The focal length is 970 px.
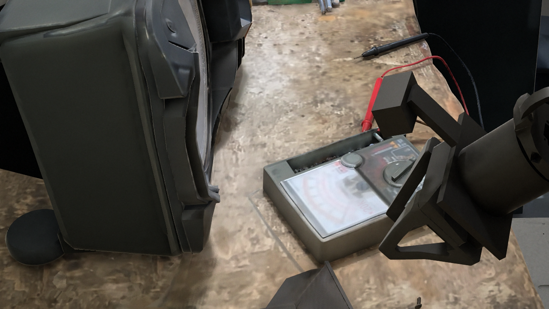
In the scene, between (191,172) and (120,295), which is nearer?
(191,172)

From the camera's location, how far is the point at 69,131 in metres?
0.804

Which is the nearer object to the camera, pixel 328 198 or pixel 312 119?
pixel 328 198

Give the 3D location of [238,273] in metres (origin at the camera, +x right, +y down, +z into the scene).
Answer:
(-0.034, 0.110, 0.894)

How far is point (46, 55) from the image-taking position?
29.76 inches

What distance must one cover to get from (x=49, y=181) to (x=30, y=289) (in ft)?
0.379

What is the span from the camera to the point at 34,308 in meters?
0.871

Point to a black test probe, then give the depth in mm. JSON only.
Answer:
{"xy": [374, 50], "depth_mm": 1149}

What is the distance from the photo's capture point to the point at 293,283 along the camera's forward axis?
0.875m

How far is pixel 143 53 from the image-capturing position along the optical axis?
743 millimetres

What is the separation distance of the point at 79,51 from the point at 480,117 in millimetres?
581

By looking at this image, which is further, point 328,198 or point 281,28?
point 281,28

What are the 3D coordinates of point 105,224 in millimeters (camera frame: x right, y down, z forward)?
(-153, 63, 873)

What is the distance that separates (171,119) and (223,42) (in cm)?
26.9

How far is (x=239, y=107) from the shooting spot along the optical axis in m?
1.088

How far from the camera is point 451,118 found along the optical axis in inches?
27.25

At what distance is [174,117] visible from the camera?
30.57 inches

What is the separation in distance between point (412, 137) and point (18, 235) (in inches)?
16.58
